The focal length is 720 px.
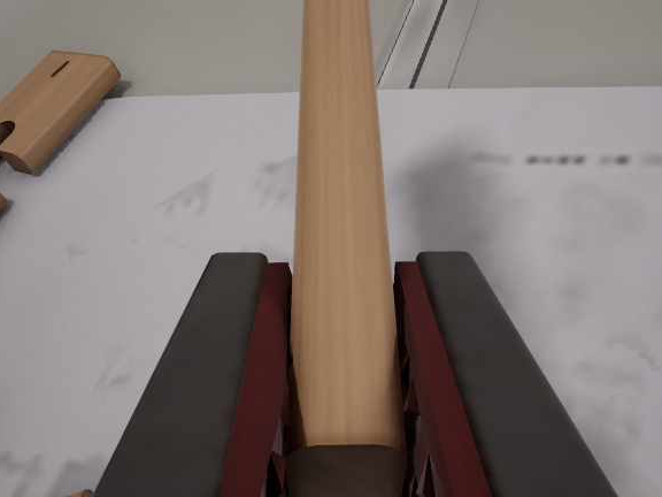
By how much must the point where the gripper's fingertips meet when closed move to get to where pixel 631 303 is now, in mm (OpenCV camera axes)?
(51, 1, 52)

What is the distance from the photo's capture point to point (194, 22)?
0.233 meters

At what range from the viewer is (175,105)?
202mm

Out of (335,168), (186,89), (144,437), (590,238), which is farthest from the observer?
(186,89)

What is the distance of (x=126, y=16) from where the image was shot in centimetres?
24.9

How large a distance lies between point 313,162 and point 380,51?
0.447ft

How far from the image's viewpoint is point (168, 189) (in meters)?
0.180

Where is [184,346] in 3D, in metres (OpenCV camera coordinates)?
(-0.010, 0.007, 0.051)

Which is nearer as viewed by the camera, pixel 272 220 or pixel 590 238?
pixel 590 238

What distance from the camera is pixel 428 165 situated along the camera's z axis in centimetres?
15.9

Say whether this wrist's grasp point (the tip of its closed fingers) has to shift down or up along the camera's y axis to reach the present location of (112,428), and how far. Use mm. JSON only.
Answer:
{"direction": "down", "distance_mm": 26}

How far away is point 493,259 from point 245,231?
0.057 m

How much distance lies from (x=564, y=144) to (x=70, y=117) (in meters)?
0.135

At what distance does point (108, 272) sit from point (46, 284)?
0.016 m

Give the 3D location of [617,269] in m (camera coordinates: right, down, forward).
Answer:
(0.052, 0.004, 0.128)

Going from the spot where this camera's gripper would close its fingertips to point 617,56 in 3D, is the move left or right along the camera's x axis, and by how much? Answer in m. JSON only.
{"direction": "right", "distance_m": 0.066}

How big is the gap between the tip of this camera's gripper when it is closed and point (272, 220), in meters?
0.093

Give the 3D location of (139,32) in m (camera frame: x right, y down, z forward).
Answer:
(-0.063, -0.071, 0.239)

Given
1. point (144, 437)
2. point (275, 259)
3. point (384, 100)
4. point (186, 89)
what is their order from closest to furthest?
point (144, 437) < point (275, 259) < point (384, 100) < point (186, 89)

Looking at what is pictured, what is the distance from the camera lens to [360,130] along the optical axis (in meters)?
0.070

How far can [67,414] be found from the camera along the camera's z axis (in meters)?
0.145

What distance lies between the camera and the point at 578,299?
0.416 feet

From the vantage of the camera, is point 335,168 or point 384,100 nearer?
point 335,168

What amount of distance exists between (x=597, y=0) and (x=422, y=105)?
54 millimetres

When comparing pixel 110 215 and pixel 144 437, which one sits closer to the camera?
pixel 144 437

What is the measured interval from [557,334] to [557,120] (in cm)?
5.4

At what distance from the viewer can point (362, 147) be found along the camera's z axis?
6.8 centimetres
